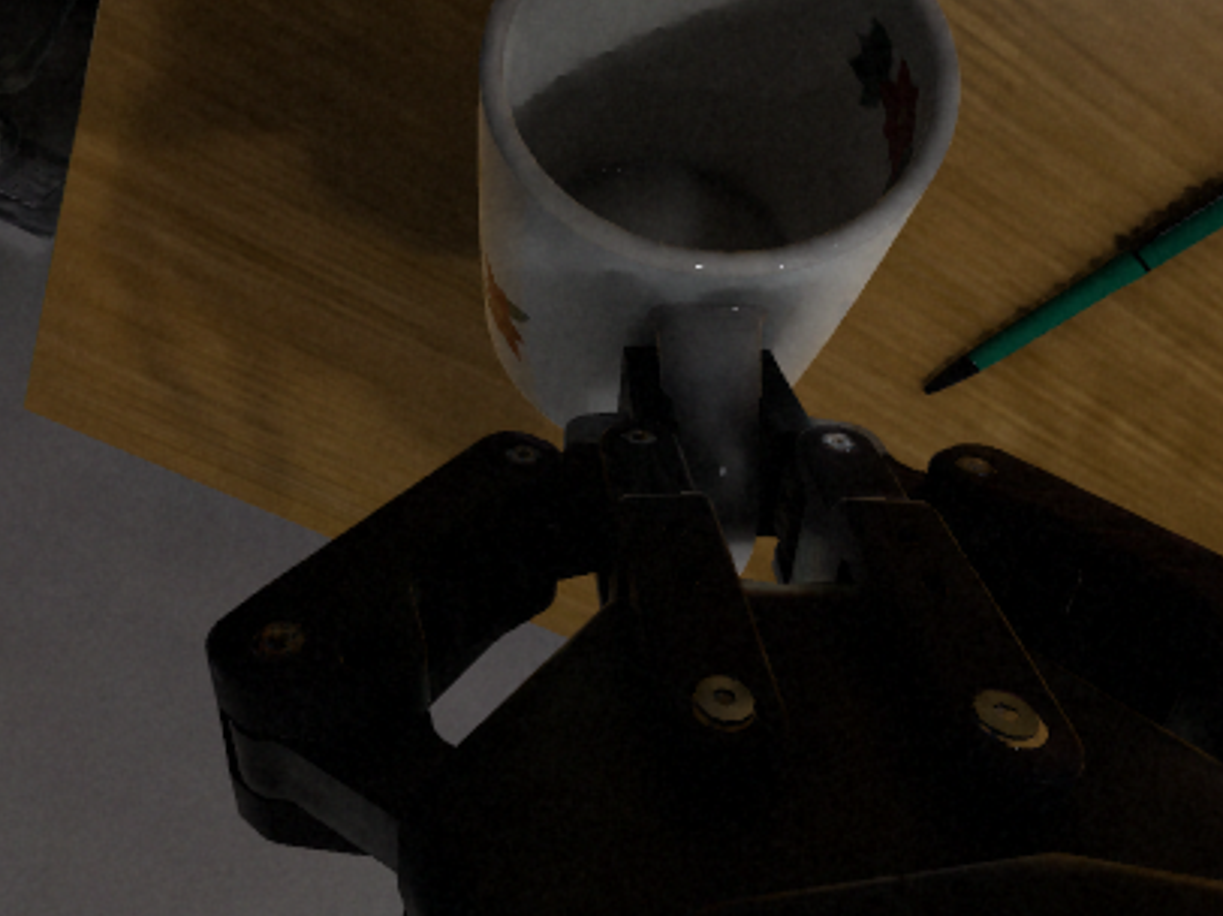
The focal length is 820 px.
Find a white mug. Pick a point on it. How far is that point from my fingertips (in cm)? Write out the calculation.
Where the fingertips would meet: pixel (689, 387), depth ≈ 17.1 cm
White mug: pixel (634, 70), depth ≈ 21.5 cm
Ahead = object depth - fingertip depth = 21.5 - 17.1 = 4.4 cm
Right of the fingertips ≈ -0.5 cm
Down from the fingertips ≈ -8.4 cm
Total distance = √(ahead² + right² + down²) = √(4.4² + (-0.5)² + (-8.4)²) = 9.5 cm
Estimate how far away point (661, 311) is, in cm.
15.0
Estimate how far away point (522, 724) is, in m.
0.080
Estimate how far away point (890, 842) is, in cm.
6.9
